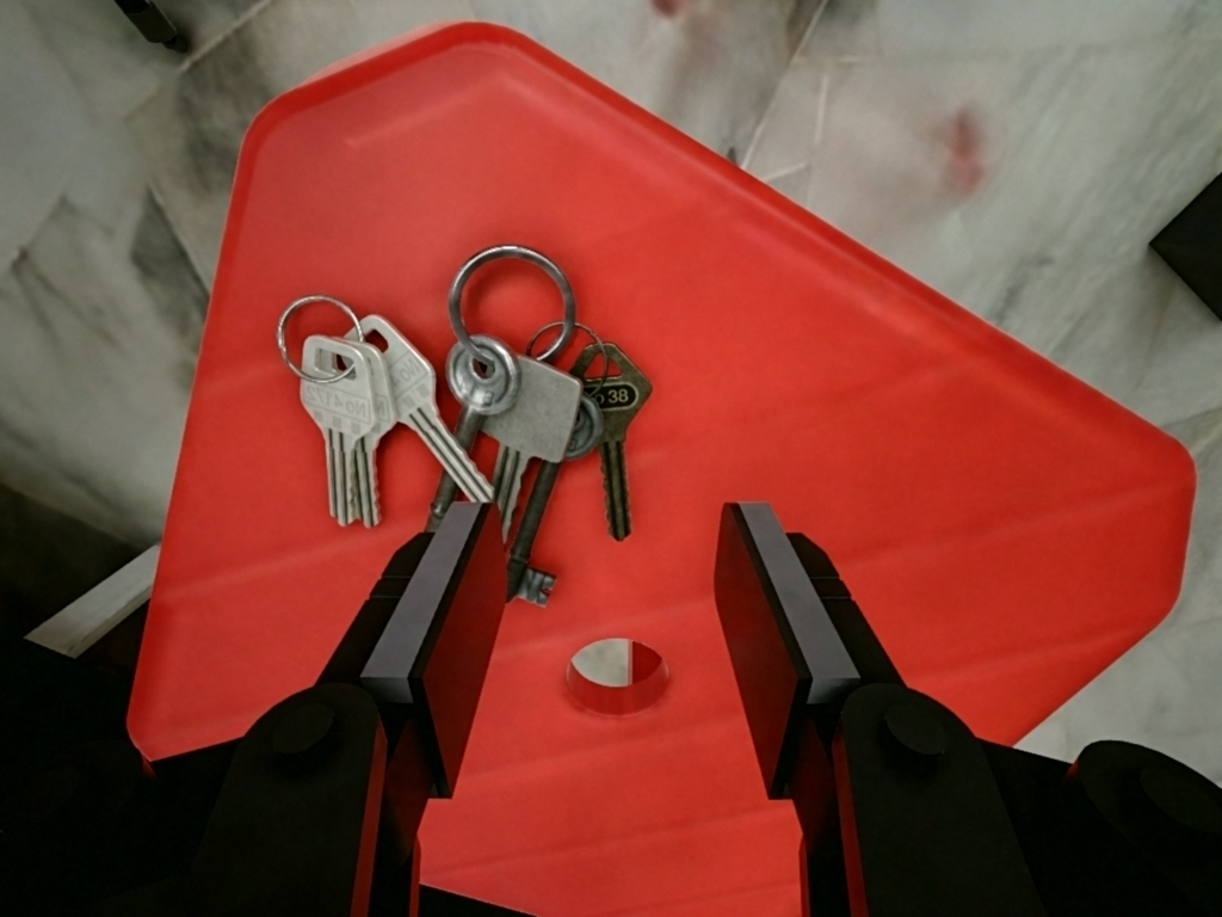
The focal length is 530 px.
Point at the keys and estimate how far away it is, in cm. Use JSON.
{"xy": [530, 391], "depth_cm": 12.2}
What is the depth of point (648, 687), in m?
0.179
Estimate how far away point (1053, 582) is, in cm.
15.2
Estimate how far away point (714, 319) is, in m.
0.121
